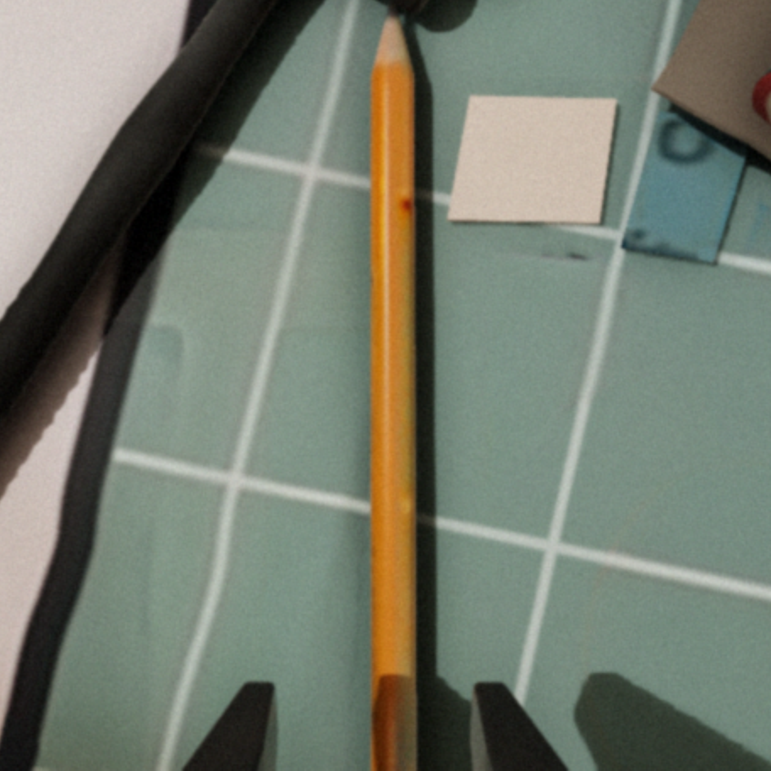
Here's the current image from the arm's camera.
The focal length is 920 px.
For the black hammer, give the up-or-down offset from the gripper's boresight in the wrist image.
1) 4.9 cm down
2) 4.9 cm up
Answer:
2
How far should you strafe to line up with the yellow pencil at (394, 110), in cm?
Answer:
0.4 cm right
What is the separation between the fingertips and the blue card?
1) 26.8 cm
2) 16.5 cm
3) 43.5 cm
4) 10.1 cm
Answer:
4
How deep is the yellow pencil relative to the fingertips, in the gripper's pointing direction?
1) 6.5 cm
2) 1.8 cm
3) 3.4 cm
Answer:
1
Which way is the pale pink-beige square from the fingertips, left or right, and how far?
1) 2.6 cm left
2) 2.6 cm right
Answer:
2
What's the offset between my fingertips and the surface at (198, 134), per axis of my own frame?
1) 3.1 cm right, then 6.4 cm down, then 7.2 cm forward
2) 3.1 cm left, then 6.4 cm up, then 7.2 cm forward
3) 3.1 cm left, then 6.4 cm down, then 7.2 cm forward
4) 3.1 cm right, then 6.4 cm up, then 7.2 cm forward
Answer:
2
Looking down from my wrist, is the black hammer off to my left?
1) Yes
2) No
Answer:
1
